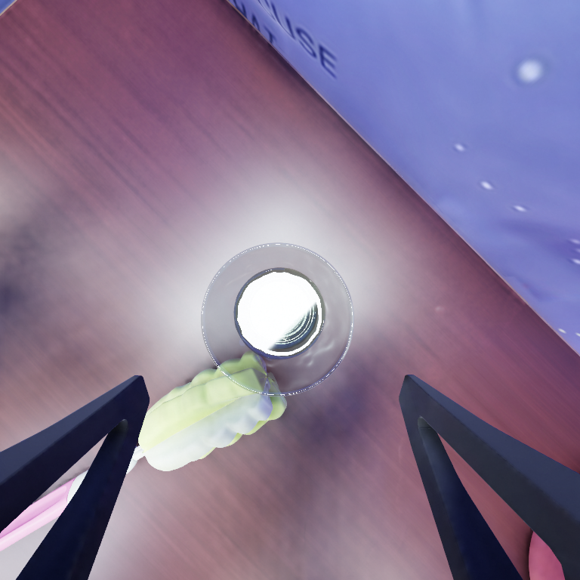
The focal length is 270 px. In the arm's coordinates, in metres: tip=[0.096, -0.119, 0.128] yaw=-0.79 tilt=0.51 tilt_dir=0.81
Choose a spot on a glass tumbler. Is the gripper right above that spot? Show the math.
Glass tumbler: at (296, 300)
Where the gripper would land: (280, 346)
Error right in the image ≈ 0.012 m
Error up in the image ≈ 0.033 m
Image right, in the arm's axes = (cos(yaw), sin(yaw)) = (cos(-0.79), sin(-0.79)) = (0.704, -0.710)
Image up, in the arm's axes = (-sin(yaw), cos(yaw)) = (0.710, 0.704)
Move = error right · image right + error up · image up = 0.012 · (0.704, -0.710) + 0.033 · (0.710, 0.704) = (0.032, 0.015) m
Goal = tip + move = (0.096, -0.119) + (0.032, 0.015) = (0.128, -0.104) m
Distance to move = √(0.032² + 0.015²) = 0.035 m
Lined up (within 0.02 m)? 0.035 ≥ 0.02, so no
